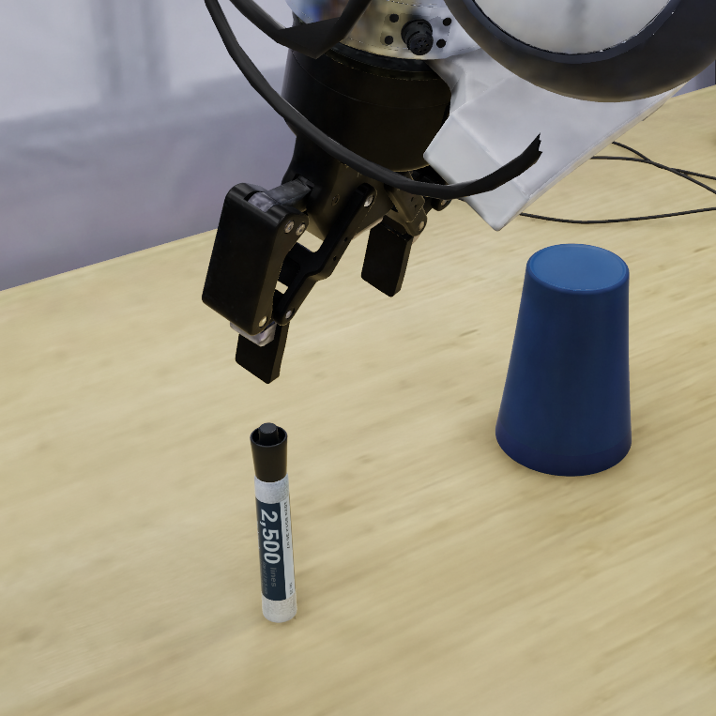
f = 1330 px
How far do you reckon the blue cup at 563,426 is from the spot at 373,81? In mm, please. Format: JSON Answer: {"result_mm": 346}
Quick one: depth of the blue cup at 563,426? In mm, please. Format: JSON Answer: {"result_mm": 788}
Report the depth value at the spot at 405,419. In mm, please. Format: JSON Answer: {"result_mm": 855}
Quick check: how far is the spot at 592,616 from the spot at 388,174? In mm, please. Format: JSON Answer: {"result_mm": 369}
